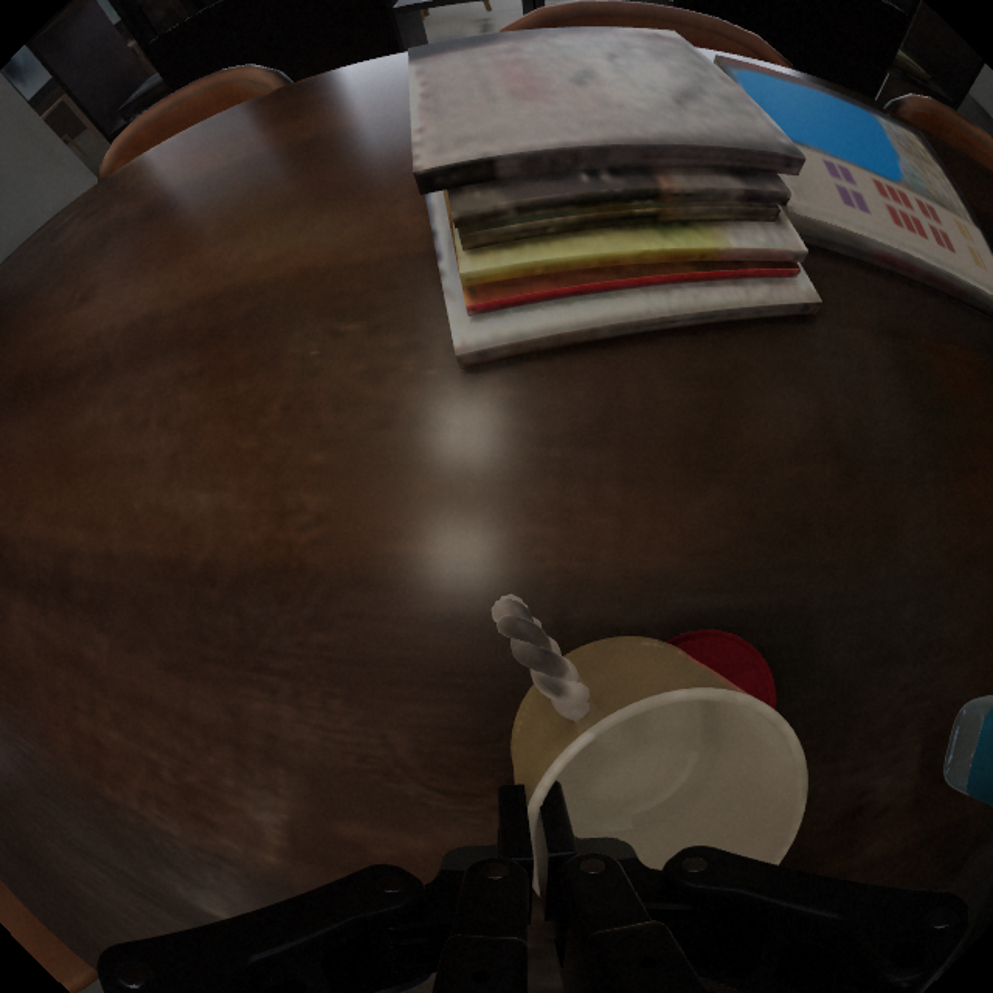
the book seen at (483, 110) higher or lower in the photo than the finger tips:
higher
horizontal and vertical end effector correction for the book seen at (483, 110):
left: 17 mm, up: 323 mm
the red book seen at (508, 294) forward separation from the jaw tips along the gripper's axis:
90 mm
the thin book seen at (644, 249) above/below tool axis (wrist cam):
up: 234 mm
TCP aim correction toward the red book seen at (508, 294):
left: 3 mm, up: 210 mm
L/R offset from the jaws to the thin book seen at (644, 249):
right: 71 mm
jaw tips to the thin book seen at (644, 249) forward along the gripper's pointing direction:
73 mm
